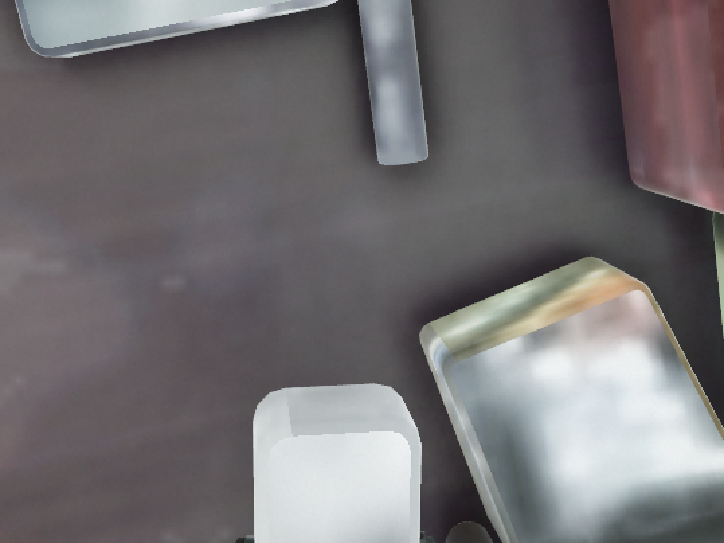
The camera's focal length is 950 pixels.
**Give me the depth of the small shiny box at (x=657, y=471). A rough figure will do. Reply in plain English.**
It's roughly 18 cm from the lens.

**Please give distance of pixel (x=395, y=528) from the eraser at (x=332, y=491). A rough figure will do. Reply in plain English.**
About 1 cm.

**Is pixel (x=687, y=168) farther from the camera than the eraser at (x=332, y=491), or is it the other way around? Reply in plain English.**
Pixel (x=687, y=168), it's more distant.

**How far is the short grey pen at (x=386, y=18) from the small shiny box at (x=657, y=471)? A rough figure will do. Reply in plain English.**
It comes to 10 cm.

